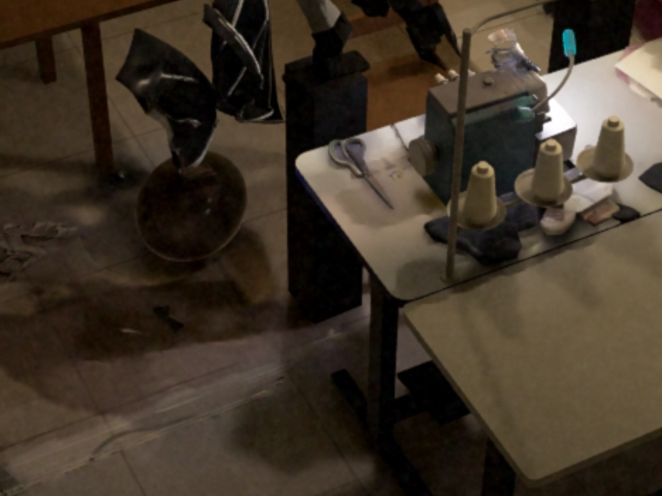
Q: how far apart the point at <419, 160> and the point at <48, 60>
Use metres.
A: 1.79 m
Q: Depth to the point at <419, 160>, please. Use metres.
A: 3.70 m
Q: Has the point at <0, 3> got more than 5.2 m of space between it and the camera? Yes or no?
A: no
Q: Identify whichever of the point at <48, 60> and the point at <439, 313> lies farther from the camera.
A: the point at <48, 60>
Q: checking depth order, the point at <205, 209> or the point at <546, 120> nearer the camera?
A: the point at <546, 120>
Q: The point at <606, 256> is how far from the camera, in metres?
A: 3.62 m
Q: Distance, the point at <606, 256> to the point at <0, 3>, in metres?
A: 1.56 m
